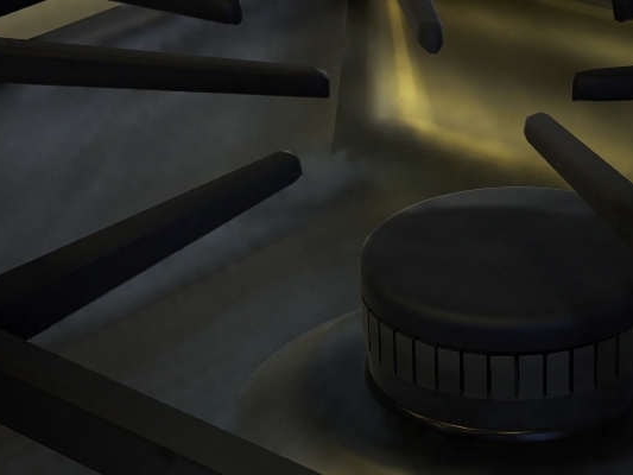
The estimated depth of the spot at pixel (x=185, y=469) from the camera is 10.4 inches.
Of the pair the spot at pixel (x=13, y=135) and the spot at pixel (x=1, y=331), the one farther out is the spot at pixel (x=13, y=135).
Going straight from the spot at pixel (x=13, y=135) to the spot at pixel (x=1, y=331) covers 7.1 inches.
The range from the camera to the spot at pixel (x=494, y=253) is 15.7 inches.
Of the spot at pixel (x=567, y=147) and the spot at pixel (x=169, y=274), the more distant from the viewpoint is the spot at pixel (x=169, y=274).
